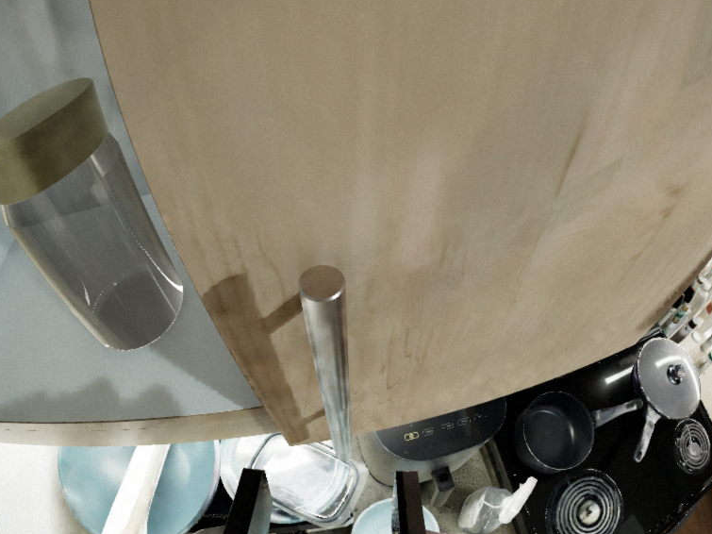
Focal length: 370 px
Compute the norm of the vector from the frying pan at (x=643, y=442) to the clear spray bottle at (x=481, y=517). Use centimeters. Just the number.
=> 46.3
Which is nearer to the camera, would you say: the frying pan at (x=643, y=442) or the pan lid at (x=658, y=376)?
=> frying pan
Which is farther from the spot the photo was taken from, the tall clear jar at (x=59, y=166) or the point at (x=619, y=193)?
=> tall clear jar at (x=59, y=166)
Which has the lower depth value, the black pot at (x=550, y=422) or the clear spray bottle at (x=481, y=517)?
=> clear spray bottle
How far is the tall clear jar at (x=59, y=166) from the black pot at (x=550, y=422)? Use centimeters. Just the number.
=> 101.0
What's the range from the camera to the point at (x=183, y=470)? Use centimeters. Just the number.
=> 52.4
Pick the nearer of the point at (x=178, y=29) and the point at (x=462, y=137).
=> point at (x=178, y=29)
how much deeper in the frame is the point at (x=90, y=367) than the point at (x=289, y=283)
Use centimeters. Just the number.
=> 13.3
